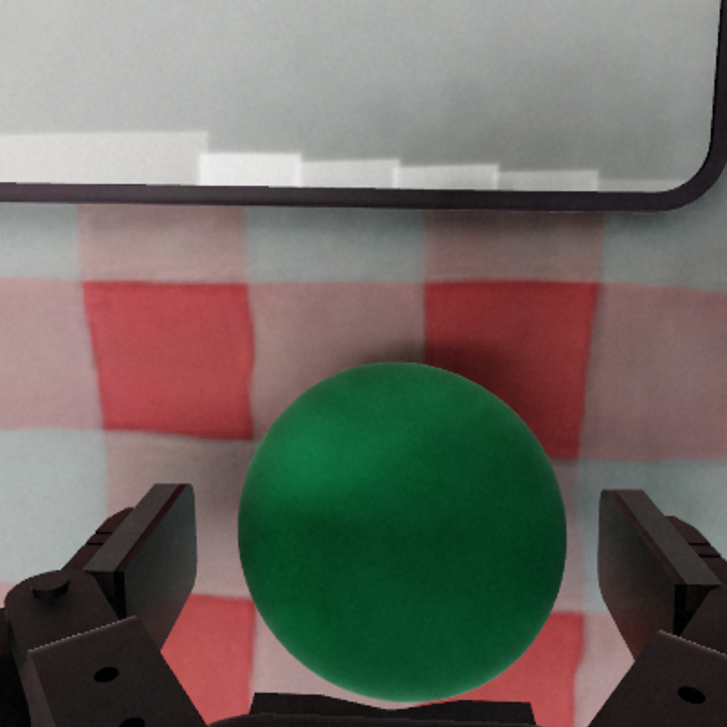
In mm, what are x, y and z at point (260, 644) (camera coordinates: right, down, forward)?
(-26, 70, 189)

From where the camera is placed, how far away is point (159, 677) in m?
0.078

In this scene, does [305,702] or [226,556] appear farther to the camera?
[226,556]

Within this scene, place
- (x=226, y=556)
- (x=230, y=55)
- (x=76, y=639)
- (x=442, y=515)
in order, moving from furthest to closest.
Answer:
(x=226, y=556) > (x=230, y=55) > (x=442, y=515) > (x=76, y=639)

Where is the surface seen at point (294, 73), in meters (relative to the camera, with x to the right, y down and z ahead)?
(-0.015, -0.065, 0.154)

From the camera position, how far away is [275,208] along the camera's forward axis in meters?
0.165

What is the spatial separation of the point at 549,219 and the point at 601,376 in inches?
1.52

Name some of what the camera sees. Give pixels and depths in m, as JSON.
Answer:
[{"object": "green ball", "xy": [349, 487], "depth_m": 0.121}]

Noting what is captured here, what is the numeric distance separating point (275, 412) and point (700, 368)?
0.099 metres

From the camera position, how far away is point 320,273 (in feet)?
0.550

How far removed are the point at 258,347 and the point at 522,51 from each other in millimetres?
89

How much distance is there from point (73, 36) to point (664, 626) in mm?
162

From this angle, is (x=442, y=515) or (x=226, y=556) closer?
(x=442, y=515)

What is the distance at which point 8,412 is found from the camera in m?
0.179

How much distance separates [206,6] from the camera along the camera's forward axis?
0.151 m

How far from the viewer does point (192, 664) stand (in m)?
0.191

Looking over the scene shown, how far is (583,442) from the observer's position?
6.87 inches

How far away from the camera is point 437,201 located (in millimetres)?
158
